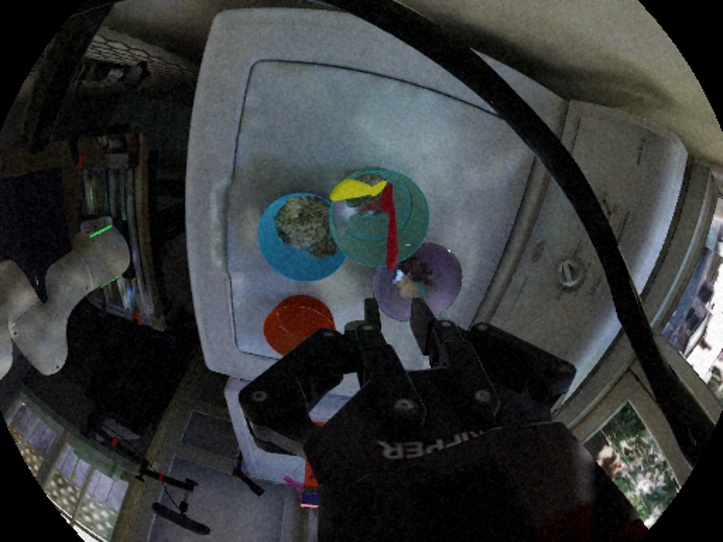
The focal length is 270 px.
### Can you tell me which is farther away, the red utensil at (386, 194) or the yellow utensil at (338, 192)?
red utensil

### Given pixel (205, 441) and the oats at (283, 212), return the one closer to the camera.
oats at (283, 212)

### how far away is the oats at (283, 212) from the small washer knob at (574, 268)
I need it in inches. Number only.
16.4

### What's the distance to the small washer knob at (574, 268) from the camera position, in inches? Number only.
11.7

